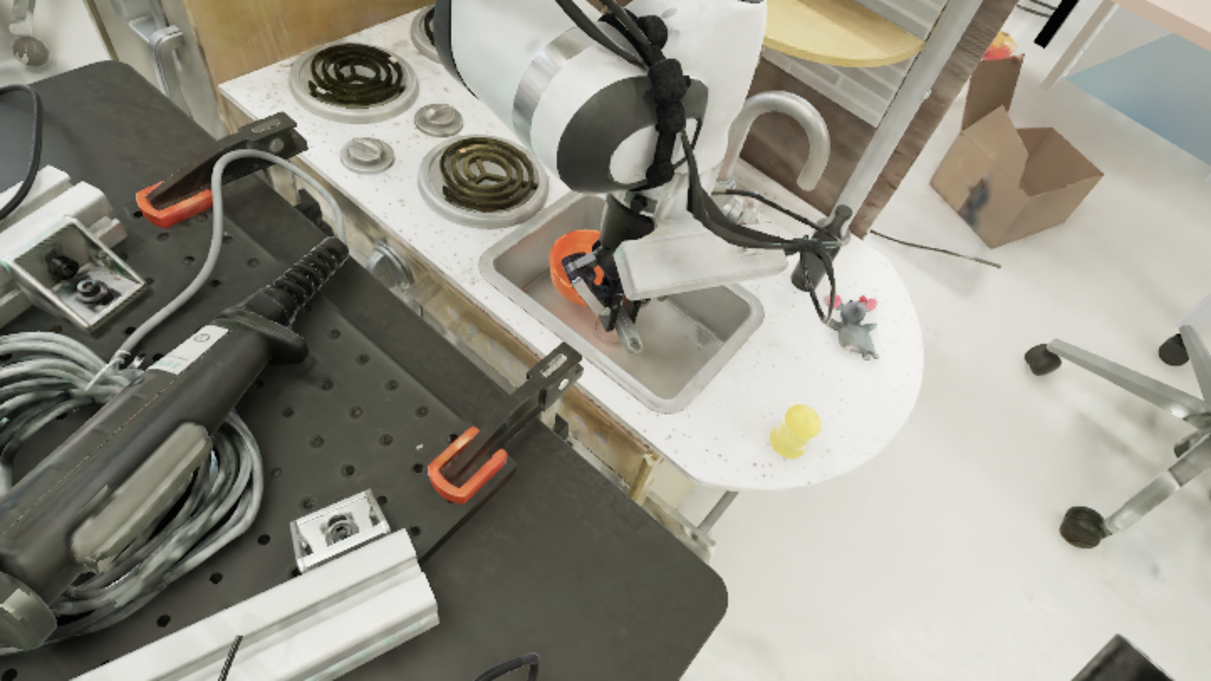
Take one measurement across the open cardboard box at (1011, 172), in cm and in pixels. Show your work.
Physical size ≈ 39.0 cm
Endpoints: (965, 102), (1048, 227)
Apparent size = sqrt((1048 - 965)^2 + (227 - 102)^2) = 150 px
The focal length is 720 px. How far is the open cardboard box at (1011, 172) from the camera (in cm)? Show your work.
Distance from the camera = focal length * physical size / apparent size = 720 * 39.0 / 150 = 187.2 cm
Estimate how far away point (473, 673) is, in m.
0.357
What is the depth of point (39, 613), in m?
0.275
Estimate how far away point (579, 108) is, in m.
0.410
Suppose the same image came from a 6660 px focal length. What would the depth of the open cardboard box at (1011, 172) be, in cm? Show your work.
Distance from the camera = focal length * physical size / apparent size = 6660 * 39.0 / 150 = 1731.6 cm
